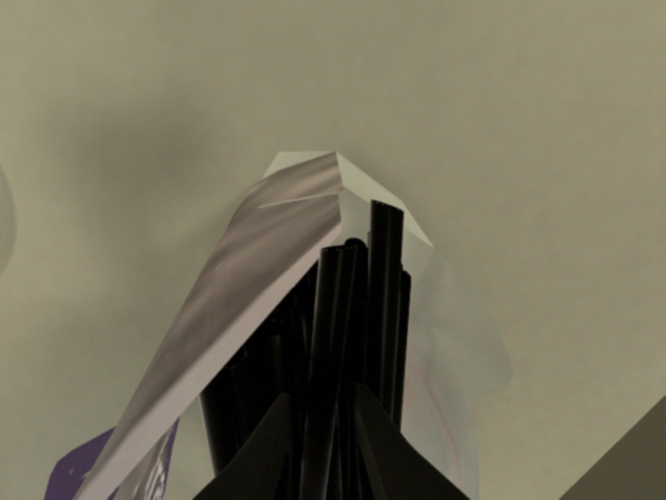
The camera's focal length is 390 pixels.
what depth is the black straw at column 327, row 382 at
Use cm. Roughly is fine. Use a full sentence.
Measured from the camera, the black straw at column 327, row 382 is 11 cm away.
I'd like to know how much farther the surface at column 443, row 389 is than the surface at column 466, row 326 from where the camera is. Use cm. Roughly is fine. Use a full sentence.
Behind the surface at column 466, row 326, at a greater camera distance, sits the surface at column 443, row 389, by 7 cm.
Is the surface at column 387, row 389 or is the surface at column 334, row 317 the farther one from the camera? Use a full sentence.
Of the surface at column 387, row 389 and the surface at column 334, row 317, the one with the larger depth is the surface at column 387, row 389.
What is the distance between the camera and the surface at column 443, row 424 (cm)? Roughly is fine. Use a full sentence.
Measured from the camera, the surface at column 443, row 424 is 17 cm away.
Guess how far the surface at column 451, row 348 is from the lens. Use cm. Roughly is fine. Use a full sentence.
The depth of the surface at column 451, row 348 is 11 cm.
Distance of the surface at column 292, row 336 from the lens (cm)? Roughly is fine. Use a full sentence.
The depth of the surface at column 292, row 336 is 12 cm.
